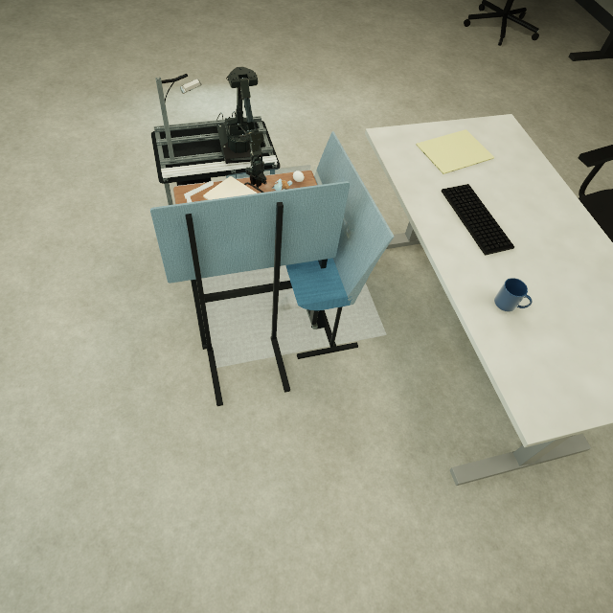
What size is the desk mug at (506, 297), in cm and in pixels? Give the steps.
Actual size ≈ 11.4 cm
Edges: (494, 302), (527, 289)
Apparent size = √((527 - 494)² + (302 - 289)²) = 35 px
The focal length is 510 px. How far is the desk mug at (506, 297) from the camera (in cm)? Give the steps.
Distance = focal length · actual size / apparent size = 510 · 11.4 / 35 = 166.1 cm
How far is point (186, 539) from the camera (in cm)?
192.2
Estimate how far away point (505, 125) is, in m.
2.37
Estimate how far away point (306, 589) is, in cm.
185.8
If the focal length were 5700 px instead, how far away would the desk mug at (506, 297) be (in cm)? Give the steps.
Distance = focal length · actual size / apparent size = 5700 · 11.4 / 35 = 1856.6 cm
